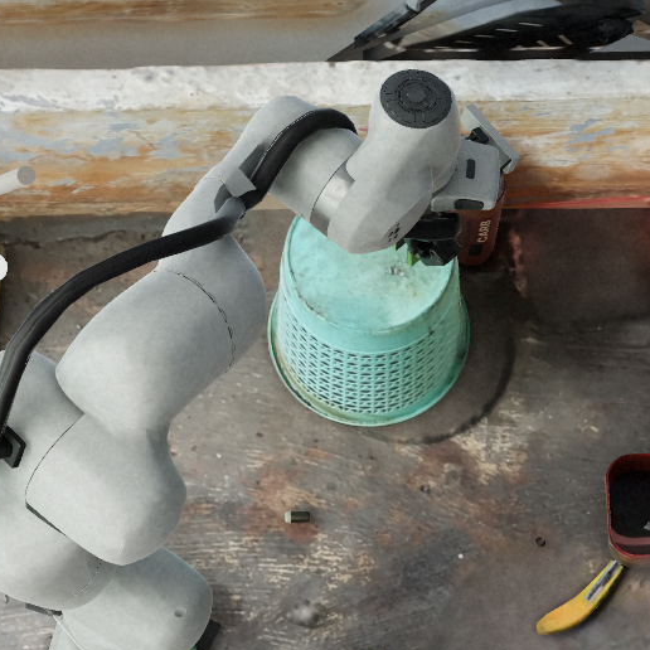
Could you tell me how far apart the red plastic tray at pixel 631,546 and the yellow utility knife at pixel 563,612 really are in m? Just the number.
Answer: 0.11
what depth is the red plastic tray at pixel 631,546 at
Measure in m. Just the number.
Answer: 2.30
Report the depth value at the yellow utility knife at pixel 563,612. Measure in m. Just the number.
Answer: 2.30
